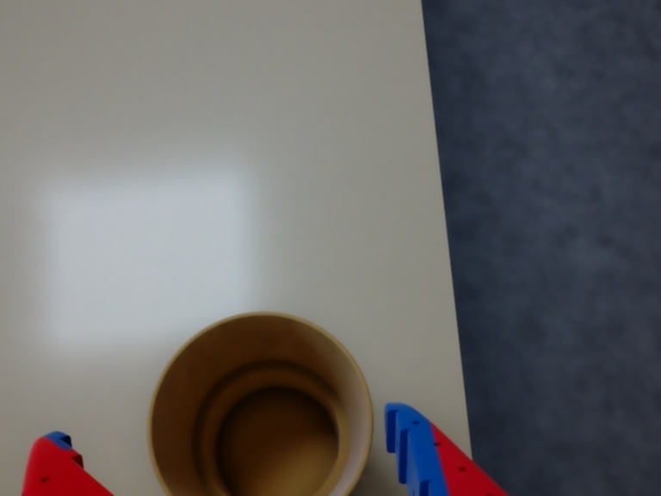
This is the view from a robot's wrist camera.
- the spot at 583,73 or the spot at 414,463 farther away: the spot at 583,73
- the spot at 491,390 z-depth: 38.6 inches
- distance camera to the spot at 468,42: 46.8 inches
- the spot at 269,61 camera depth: 11.4 inches
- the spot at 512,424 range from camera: 38.0 inches
